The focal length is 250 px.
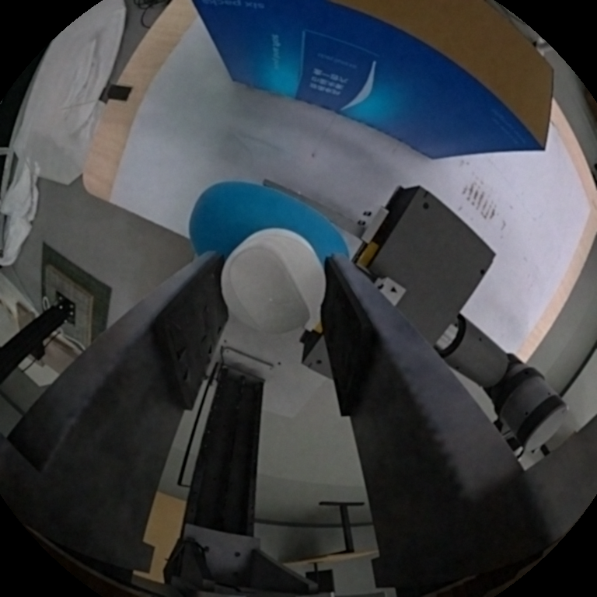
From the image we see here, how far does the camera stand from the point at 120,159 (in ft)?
0.728

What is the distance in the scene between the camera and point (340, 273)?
2.44 inches

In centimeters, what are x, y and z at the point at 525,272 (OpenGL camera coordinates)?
(40.2, 4.6, -30.4)

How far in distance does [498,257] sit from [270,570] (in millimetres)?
588

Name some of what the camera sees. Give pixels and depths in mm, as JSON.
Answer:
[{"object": "white cloth", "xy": [76, 131], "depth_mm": 584}]

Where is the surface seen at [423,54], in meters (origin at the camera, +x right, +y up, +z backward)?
(0.067, 0.132, -0.073)

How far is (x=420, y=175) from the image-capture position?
0.799 ft

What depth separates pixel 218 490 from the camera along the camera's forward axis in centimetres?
40.1

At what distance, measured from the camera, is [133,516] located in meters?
0.020

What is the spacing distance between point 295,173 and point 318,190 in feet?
0.103

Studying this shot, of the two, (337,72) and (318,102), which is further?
(318,102)

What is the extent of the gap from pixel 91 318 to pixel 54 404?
4.973 feet

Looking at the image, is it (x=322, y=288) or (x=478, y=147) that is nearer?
(x=322, y=288)

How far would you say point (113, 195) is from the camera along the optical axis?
0.232 metres

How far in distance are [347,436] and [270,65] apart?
182.1 centimetres

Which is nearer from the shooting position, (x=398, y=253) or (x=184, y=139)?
(x=398, y=253)

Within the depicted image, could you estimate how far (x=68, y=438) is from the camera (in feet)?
0.047

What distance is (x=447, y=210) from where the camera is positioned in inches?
5.35
